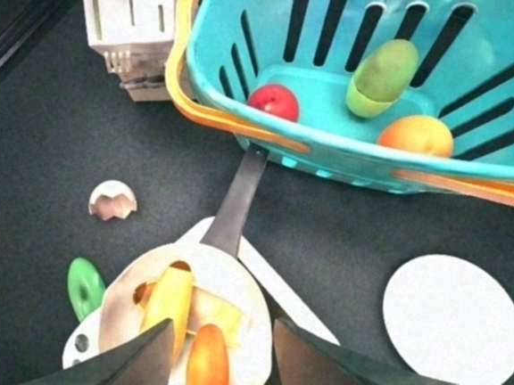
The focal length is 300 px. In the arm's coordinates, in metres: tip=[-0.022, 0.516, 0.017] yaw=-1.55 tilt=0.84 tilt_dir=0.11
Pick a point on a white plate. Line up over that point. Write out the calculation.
White plate: pixel (483, 339)
Spot straight below the gripper: (234, 311)
Offset right in the image ≈ 0.191 m
Offset up in the image ≈ -0.021 m
Image right, in the arm's axes = (cos(yaw), sin(yaw)) = (cos(-1.55), sin(-1.55)) = (0.021, -1.000)
Image up, in the arm's axes = (-sin(yaw), cos(yaw)) = (1.000, 0.021)
Move = offset right * image right + offset up * image up = 0.191 * (0.021, -1.000) + (-0.021) * (1.000, 0.021) = (-0.017, -0.191) m
New position = tip + move = (-0.022, 0.516) + (-0.017, -0.191) = (-0.039, 0.325) m
Length of the move = sqrt((-0.017)^2 + (-0.191)^2) = 0.192 m
Lined up before the move (within 0.02 m)? 0.192 >= 0.02, so no
